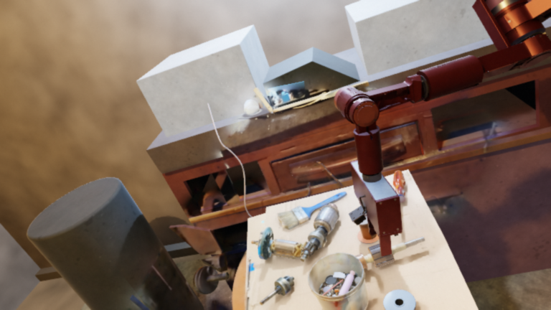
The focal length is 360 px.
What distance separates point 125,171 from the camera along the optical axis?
2027mm

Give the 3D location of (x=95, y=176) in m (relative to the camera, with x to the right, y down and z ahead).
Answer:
(-1.033, 0.125, 2.077)

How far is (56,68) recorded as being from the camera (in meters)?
1.761

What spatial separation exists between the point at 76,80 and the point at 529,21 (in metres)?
1.823

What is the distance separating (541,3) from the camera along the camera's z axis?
66.7cm

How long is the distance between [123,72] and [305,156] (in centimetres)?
104.5

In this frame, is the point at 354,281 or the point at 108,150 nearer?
the point at 354,281

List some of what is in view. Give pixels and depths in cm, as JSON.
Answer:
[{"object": "rotor", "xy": [267, 249], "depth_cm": 93.5}, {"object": "metal shaft", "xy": [280, 288], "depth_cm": 81.3}, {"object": "grey parts tub", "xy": [346, 301], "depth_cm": 67.8}, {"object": "blue handled paint brush", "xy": [288, 222], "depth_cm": 102.0}, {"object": "angular box", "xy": [288, 74], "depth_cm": 107.7}]

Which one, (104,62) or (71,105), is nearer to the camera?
(104,62)

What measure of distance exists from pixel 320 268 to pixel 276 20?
1.095 metres

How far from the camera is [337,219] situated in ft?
3.136

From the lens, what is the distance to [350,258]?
74.9 cm

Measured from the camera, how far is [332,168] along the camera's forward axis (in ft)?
4.044

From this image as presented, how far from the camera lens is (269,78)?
3.658 feet

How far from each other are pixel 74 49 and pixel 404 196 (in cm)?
160.1

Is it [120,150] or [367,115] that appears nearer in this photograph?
[367,115]

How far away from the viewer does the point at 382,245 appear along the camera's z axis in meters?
0.742

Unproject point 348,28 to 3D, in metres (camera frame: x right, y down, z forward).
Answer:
(0.298, -0.518, 1.485)
